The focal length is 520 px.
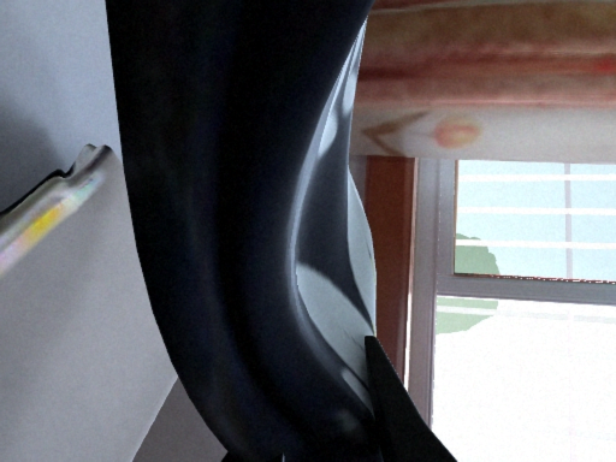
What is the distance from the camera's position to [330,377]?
0.091 m

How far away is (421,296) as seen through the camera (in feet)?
3.836

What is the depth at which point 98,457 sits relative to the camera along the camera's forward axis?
9.37 inches

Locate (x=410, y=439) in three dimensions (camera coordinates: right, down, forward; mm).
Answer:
(18, 37, 94)

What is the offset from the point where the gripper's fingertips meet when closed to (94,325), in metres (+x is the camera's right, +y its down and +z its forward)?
(-0.103, 0.013, 0.106)

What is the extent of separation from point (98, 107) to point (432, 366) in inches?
38.84

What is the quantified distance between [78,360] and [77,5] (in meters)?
0.185

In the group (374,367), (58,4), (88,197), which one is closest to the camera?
(374,367)

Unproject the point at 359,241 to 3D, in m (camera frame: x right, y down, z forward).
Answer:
(0.013, 0.003, 0.133)

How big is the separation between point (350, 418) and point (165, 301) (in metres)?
0.058

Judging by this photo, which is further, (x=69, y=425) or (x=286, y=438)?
(x=69, y=425)

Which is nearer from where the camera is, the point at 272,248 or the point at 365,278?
the point at 272,248

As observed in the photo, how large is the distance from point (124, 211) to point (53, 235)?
0.151 feet

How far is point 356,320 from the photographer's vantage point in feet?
0.415

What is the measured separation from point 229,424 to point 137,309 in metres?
0.210

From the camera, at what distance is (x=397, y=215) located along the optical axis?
112.5 cm

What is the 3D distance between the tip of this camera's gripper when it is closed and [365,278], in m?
0.021

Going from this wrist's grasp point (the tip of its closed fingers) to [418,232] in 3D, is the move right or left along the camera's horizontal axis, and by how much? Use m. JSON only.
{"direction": "right", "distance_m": 0.247}

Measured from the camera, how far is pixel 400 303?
108.1 centimetres

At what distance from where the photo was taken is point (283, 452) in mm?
91

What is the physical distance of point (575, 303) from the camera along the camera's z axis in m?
1.094

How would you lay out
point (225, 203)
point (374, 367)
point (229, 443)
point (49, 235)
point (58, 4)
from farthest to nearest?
point (58, 4) → point (49, 235) → point (374, 367) → point (229, 443) → point (225, 203)

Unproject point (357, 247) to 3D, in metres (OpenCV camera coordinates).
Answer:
(0.013, 0.004, 0.133)

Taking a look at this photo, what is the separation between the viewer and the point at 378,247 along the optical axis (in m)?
1.119

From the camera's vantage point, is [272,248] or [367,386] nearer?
[272,248]

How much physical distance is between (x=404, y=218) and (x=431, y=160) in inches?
7.82

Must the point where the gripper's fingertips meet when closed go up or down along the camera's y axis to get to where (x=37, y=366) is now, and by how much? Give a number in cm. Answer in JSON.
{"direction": "down", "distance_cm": 2.4}
